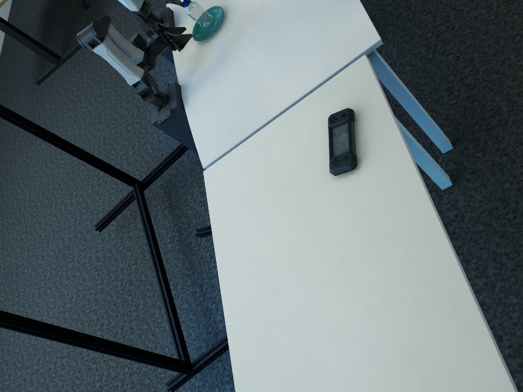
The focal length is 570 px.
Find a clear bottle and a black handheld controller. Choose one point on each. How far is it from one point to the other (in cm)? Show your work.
Clear bottle: pixel (195, 10), depth ≈ 224.4 cm
Black handheld controller: pixel (342, 130), depth ≈ 162.7 cm
Gap across the image ≈ 73.8 cm
Depth gap = 224.4 − 162.7 = 61.7 cm
Straight-line distance = √(gap across the image² + depth gap²) = √(73.8² + 61.7²) = 96.2 cm
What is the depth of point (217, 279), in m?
2.782
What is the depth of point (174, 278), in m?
2.983
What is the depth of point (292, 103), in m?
1.843
